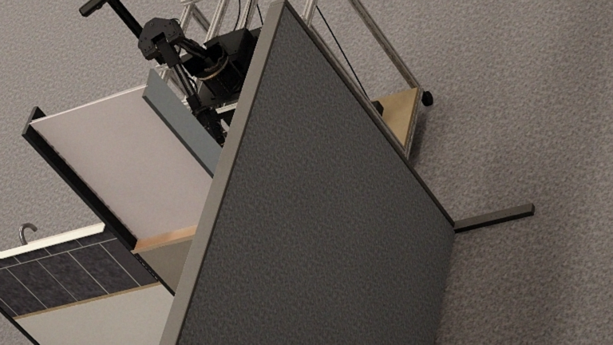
quick q: the surface at x=114, y=343 under 26 ft from the cam?
Yes

the depth at the surface at x=465, y=321 in feet? Leave out the unit.
13.1

From this vantage point, how far off is the surface at x=350, y=71 in feet? Leave out the unit.
16.4

What depth would a depth sensor at the camera report for the surface at x=206, y=57 in feet? Leave out the unit.
13.2

